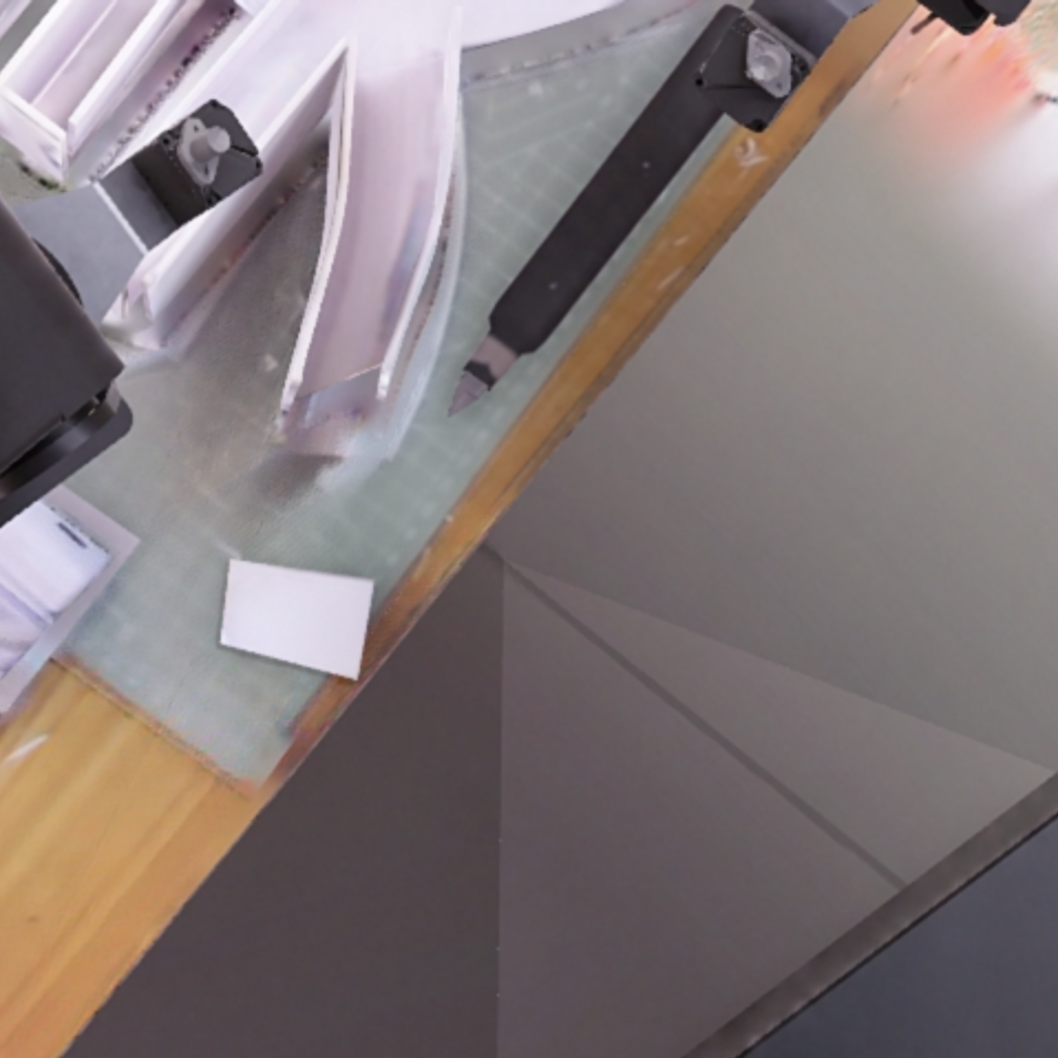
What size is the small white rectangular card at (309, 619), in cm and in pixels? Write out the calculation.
Actual span ≈ 4.7 cm
Opposite edges: (225, 605), (366, 629)
Apparent span = √((366 - 225)² + (629 - 605)²) = 143 px
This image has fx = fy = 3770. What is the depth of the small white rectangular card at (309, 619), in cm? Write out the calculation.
Depth = focal length × actual span / apparent span = 3770 × 4.7 / 143 = 123.9 cm
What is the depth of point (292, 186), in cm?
127.7
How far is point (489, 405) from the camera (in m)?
1.272
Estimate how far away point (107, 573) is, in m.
1.244
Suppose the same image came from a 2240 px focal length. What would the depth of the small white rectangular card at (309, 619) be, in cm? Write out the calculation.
Depth = focal length × actual span / apparent span = 2240 × 4.7 / 143 = 73.6 cm
